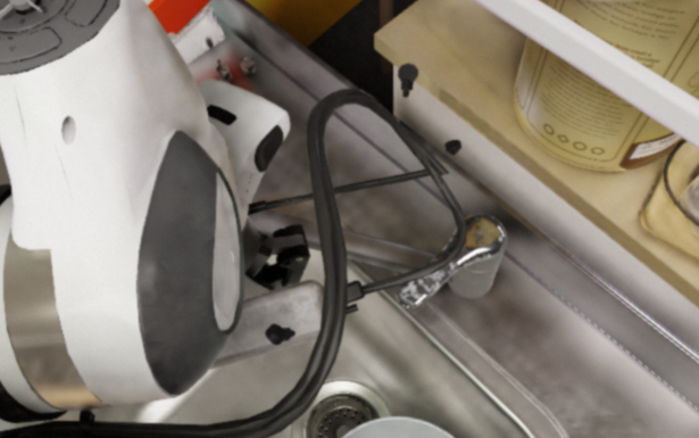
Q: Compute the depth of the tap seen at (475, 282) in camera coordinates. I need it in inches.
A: Estimated at 22.8 inches.
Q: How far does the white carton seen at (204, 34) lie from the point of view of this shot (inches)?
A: Depth: 29.9 inches.
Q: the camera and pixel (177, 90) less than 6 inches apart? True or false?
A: false
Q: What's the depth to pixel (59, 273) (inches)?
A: It's roughly 8.6 inches from the lens.
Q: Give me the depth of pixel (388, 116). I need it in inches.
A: Approximately 14.0 inches.
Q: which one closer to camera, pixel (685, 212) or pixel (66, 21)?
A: The nearer one is pixel (66, 21).
